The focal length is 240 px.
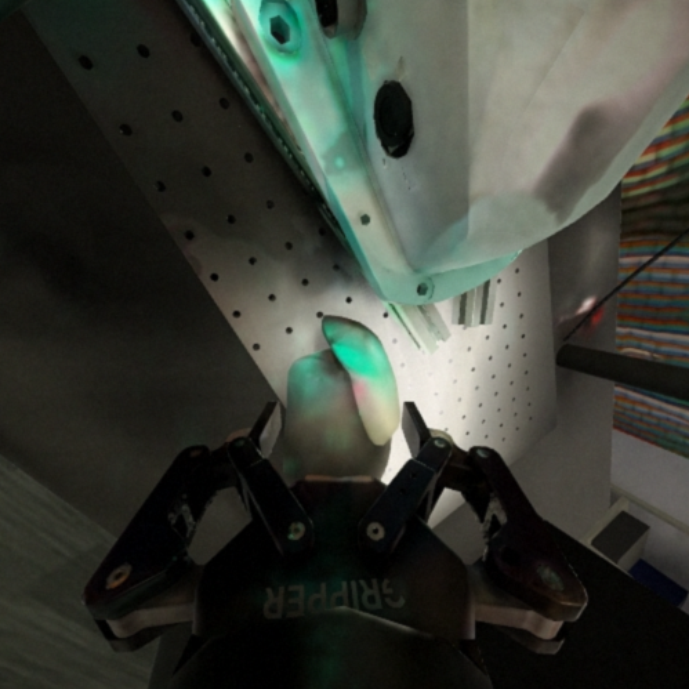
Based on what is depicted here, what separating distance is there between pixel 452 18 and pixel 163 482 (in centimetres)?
17.9

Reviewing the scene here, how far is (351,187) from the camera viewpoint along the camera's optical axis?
12.3 centimetres

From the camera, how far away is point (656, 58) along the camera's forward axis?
6.2 cm

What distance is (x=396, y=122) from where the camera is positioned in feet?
0.31

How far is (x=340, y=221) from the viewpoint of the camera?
0.13 meters

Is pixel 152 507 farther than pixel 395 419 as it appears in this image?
No

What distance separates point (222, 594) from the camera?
66 mm

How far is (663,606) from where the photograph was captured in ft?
0.88

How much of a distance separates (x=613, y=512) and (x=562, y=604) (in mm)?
1987

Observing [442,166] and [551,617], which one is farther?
[442,166]

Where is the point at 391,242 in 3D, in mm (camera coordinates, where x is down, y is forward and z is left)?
(-59, 138, -27)

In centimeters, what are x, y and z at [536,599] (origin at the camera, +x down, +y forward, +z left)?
(7.2, 6.6, -5.4)

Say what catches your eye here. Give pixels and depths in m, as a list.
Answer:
- light grey rounded gadget (352, 403): 0.128 m

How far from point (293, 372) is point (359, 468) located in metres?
0.07

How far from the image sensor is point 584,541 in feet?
3.86

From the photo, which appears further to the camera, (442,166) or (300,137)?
(300,137)

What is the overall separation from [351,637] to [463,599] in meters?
0.04

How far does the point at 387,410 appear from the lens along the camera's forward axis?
4.74 inches
